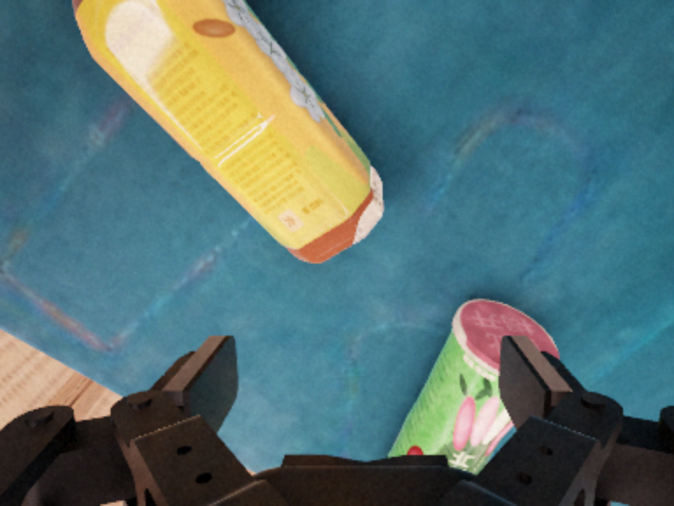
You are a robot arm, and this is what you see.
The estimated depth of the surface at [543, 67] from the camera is 23.8 centimeters.
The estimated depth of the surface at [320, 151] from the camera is 21.9 centimeters.
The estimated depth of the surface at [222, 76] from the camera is 19.3 centimeters.
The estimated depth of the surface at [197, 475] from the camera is 7.4 centimeters.
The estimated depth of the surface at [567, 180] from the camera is 26.4 centimeters.
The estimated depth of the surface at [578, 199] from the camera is 26.9 centimeters.
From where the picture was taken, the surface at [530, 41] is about 23.3 centimeters away.
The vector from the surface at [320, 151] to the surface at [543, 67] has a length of 13.1 centimeters.
